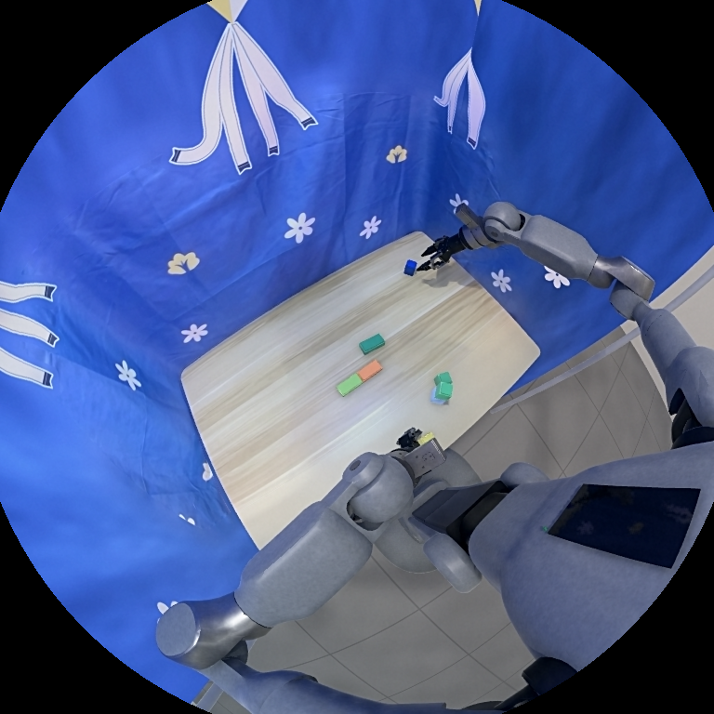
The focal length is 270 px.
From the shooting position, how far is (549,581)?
0.407 ft

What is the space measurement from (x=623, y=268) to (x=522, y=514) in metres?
0.507

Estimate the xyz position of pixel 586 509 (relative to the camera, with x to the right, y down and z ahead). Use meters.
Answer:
(0.219, 0.146, 0.155)

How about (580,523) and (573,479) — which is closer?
(580,523)

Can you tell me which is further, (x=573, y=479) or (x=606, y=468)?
(x=573, y=479)

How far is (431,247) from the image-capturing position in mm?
737

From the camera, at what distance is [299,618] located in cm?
20.5

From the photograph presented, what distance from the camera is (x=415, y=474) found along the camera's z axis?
364 mm

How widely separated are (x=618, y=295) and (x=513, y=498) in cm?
46.7

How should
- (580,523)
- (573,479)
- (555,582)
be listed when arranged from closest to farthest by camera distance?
(555,582) < (580,523) < (573,479)

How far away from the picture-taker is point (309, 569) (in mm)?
232

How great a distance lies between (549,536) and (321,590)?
10.20 inches

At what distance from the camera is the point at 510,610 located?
144 mm

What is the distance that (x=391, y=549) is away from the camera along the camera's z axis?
894 mm

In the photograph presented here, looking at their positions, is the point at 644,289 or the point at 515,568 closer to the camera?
the point at 515,568

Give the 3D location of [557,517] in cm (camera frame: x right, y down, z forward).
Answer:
(20.7, 16.6, 18.3)

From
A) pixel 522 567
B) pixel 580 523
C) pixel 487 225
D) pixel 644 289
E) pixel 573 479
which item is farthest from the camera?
pixel 487 225

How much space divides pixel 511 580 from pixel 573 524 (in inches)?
3.31

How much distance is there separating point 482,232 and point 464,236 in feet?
0.163

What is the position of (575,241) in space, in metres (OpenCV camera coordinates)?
(0.471, -0.250, 0.398)

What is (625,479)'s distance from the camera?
0.467 ft

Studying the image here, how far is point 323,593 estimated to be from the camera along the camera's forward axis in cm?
22.6

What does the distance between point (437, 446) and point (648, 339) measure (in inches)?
16.55
